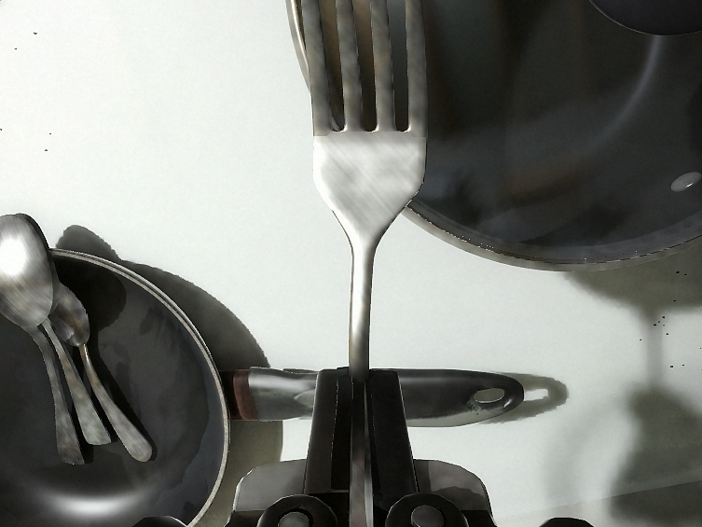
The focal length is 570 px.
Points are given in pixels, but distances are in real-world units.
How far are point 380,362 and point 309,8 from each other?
26.5cm

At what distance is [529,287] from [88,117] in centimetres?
26.9

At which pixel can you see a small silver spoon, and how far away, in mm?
[70, 329], 344 mm

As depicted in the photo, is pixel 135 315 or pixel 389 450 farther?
pixel 135 315

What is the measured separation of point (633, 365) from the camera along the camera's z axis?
0.34 metres

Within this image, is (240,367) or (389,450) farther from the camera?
(240,367)

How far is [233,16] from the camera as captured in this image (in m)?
0.30

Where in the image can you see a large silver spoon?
(23, 254)

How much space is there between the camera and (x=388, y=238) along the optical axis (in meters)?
0.33

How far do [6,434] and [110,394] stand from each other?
0.252 ft

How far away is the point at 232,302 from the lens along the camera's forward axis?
13.47 inches

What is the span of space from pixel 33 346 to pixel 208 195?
0.15 m

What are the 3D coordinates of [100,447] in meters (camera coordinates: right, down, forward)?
(-0.161, 0.118, 0.366)

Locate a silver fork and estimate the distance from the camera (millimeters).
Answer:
(371, 180), 119 millimeters

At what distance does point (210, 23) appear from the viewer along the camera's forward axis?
0.30 m

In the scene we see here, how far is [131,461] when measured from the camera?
0.37m

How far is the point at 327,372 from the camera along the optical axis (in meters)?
0.12

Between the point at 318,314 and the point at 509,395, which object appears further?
the point at 318,314

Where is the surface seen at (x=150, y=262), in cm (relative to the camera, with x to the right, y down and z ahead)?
(-11.9, -0.1, 33.7)

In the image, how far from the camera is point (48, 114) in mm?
317
